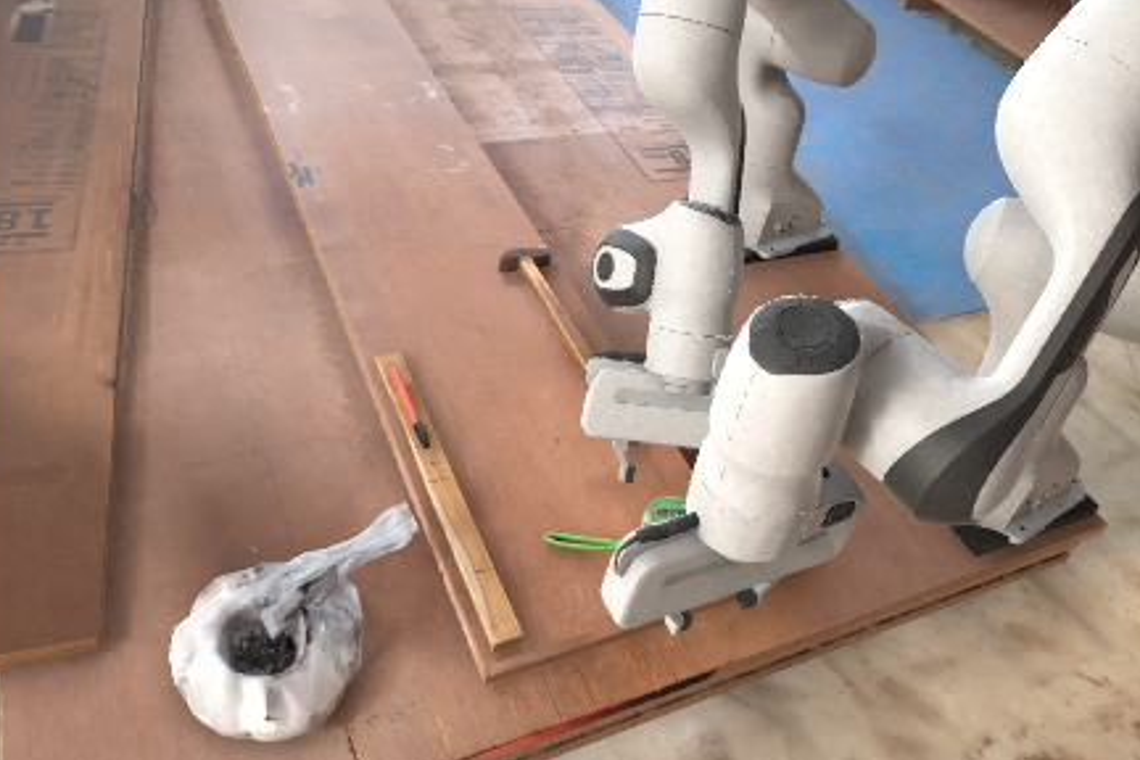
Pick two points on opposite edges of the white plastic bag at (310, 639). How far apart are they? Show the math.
Real size: about 14.5 cm
Edge pixels: (279, 562), (337, 703)
Apparent size = sqrt((337 - 279)^2 + (703 - 562)^2) = 152 px
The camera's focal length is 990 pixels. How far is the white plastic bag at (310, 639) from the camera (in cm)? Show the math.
Depth = focal length * real size / apparent size = 990 * 14.5 / 152 = 94.4 cm
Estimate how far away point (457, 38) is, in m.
2.00
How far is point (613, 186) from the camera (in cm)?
166.7
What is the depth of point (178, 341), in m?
1.21
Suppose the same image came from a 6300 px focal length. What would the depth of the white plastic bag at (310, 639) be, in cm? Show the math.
Depth = focal length * real size / apparent size = 6300 * 14.5 / 152 = 601.0 cm
